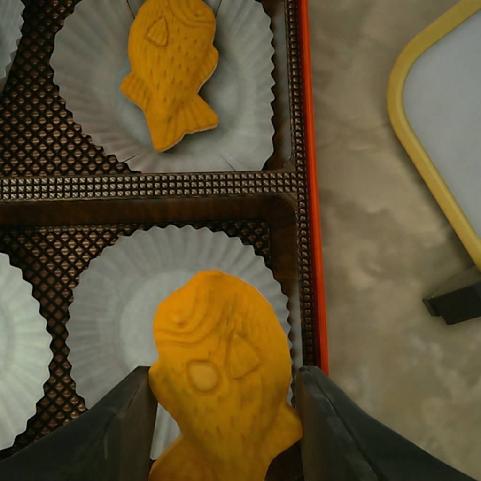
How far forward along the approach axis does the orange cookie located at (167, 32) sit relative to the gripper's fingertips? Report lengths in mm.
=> ~126 millimetres
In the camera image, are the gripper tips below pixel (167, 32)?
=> yes
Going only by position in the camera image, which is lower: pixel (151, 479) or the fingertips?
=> pixel (151, 479)
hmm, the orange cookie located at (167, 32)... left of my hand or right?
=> left
